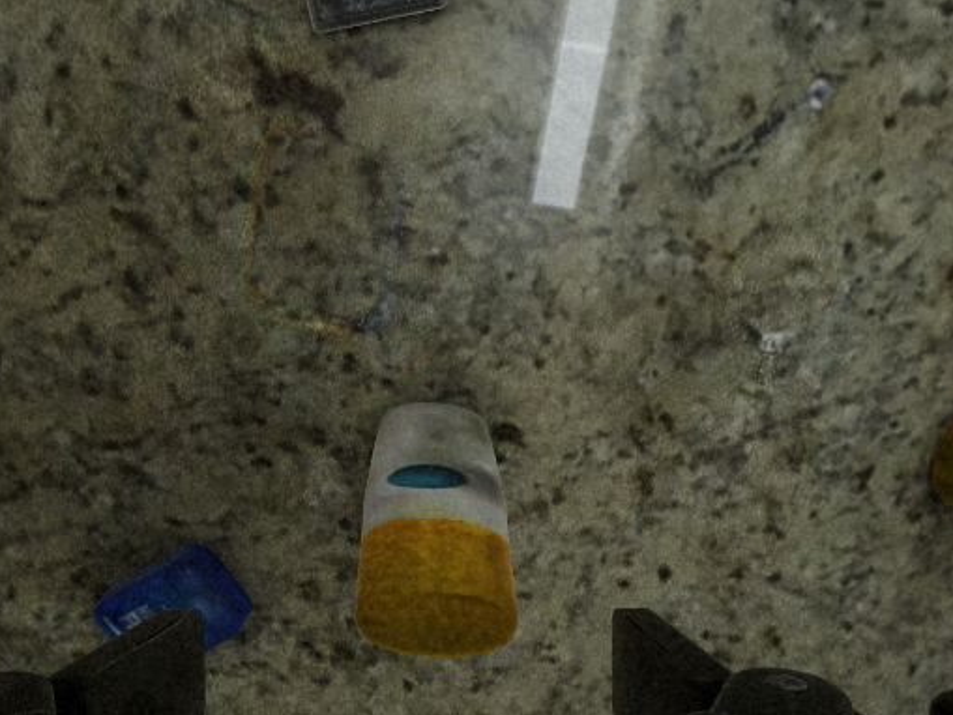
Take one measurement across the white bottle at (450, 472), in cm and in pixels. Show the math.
Actual size ≈ 3.9 cm
Opposite edges: (370, 469), (499, 474)
Apparent size = √((499 − 370)² + (474 − 469)²) = 129 px
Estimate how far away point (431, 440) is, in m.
0.191
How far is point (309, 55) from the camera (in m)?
0.190
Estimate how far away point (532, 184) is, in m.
0.203
